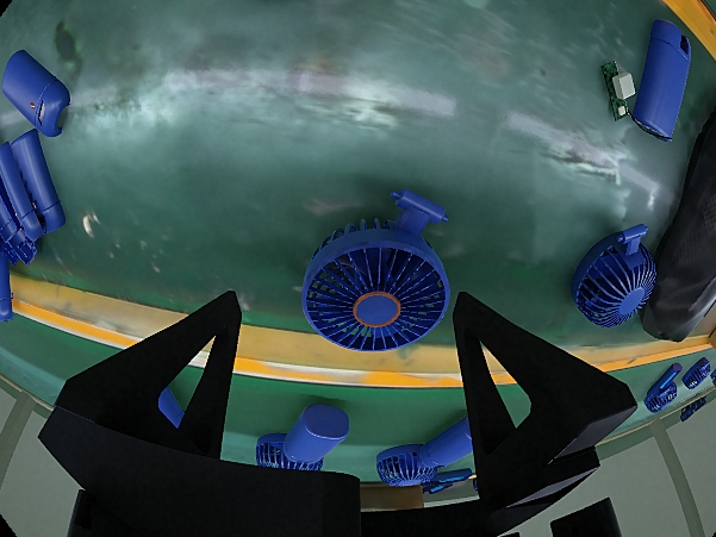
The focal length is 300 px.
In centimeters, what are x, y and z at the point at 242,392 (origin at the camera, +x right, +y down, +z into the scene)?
(-11.0, 11.7, 25.7)

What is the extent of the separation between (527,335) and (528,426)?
26mm

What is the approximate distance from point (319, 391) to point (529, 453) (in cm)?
21.8

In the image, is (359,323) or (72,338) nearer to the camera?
(359,323)

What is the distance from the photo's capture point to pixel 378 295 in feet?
0.530

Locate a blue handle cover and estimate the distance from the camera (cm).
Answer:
(44, 201), 15.1 cm

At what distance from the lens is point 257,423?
0.982 feet

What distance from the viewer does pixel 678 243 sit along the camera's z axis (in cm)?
16.5

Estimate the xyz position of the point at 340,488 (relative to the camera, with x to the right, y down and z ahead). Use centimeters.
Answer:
(-0.3, 3.3, 3.7)

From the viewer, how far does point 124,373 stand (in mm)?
53

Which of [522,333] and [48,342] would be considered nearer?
[522,333]

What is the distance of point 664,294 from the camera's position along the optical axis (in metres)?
0.192

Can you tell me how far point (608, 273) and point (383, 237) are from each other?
0.680ft

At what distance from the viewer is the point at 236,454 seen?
376 mm

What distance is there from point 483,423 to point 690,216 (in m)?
0.271

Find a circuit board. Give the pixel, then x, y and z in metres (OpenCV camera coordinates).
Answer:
[621,81], at (0.160, -0.114, 0.109)

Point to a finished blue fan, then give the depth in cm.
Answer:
(322, 422), 23.5 cm

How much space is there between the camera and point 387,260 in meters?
0.185

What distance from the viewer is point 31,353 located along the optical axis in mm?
253

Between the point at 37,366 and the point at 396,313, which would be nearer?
the point at 396,313
